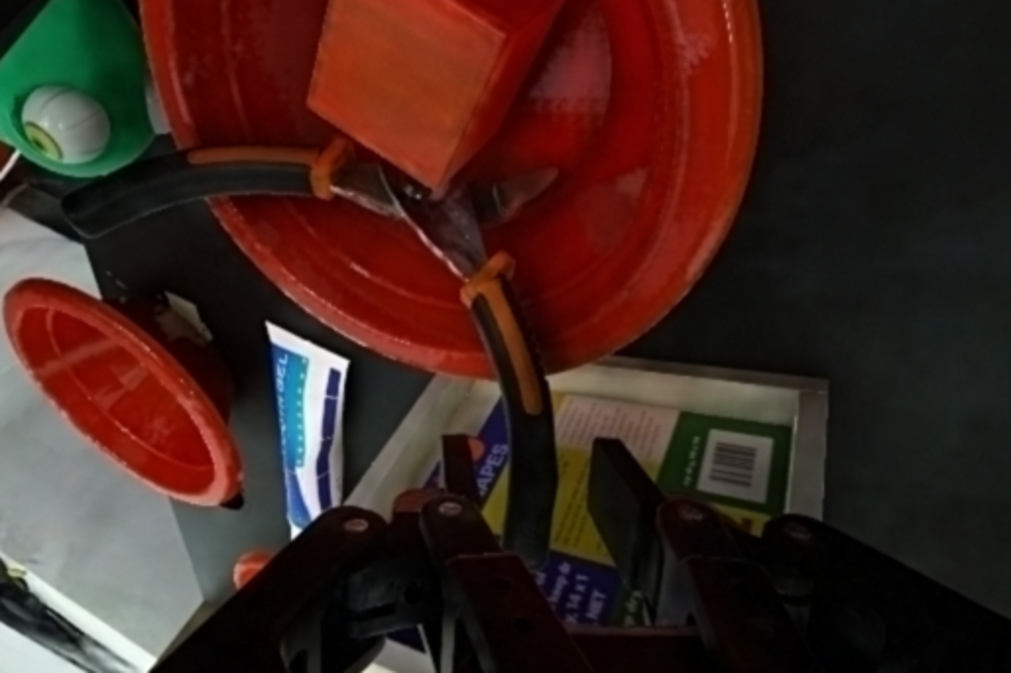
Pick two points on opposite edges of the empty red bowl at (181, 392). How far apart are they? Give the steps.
True size ≈ 15.5 cm
Opposite edges: (35, 277), (241, 483)
Size in pixels = √((241 - 35)² + (483 - 277)²) = 291 px
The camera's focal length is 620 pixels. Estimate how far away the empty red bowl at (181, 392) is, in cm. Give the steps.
Depth = focal length × true size / size in pixels = 620 × 15.5 / 291 = 33.0 cm
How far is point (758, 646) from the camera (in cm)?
8.2
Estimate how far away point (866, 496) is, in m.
0.228
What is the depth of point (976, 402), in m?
0.190
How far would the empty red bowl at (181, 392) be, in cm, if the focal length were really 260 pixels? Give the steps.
Depth = focal length × true size / size in pixels = 260 × 15.5 / 291 = 13.8 cm
